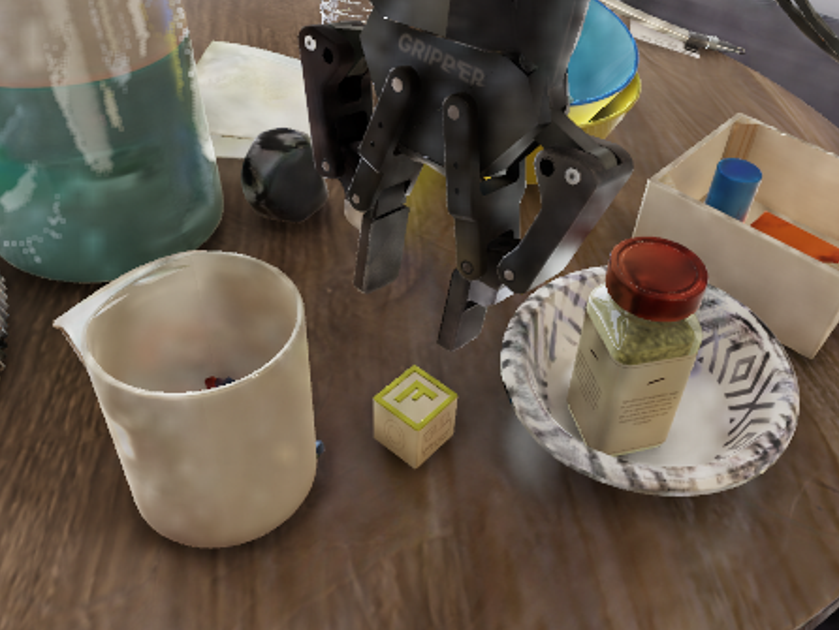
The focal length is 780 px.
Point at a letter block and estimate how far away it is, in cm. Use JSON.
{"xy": [403, 425], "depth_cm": 36.2}
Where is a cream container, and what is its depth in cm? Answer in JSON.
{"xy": [177, 472], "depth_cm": 29.3}
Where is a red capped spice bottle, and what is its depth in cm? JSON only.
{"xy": [631, 350], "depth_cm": 33.7}
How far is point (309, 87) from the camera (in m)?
0.304
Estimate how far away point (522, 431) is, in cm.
40.2
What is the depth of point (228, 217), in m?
0.503
